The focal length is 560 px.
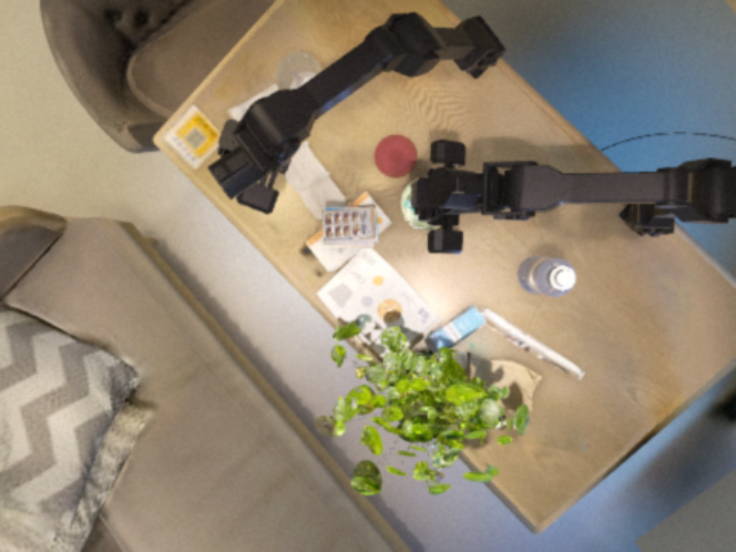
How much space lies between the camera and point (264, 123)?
0.729m

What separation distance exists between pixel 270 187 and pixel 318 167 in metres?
0.275

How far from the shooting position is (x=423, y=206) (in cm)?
87.9

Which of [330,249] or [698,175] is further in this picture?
[330,249]

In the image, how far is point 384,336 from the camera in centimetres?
101.2

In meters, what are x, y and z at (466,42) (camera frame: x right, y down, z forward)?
(0.168, -0.397, 0.954)

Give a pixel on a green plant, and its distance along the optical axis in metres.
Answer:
(416, 387), 0.968 metres

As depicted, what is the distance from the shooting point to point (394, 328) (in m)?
1.012

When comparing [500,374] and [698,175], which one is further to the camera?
[500,374]

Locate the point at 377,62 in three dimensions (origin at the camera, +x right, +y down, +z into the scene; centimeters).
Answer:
(1.3, -28.5, 74.7)

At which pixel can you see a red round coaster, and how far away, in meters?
(394, 157), 1.167 meters

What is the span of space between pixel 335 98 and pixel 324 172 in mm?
428

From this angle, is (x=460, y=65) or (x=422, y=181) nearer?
(x=422, y=181)

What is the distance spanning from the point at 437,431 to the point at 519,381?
9.39 inches

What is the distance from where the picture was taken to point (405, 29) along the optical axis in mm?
802

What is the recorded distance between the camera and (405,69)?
794 millimetres

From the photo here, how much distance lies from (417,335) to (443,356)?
215 millimetres

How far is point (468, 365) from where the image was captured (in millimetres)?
1153

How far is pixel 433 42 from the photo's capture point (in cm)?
80.5

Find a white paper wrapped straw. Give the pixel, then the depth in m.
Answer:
[499,321], 1.160 m
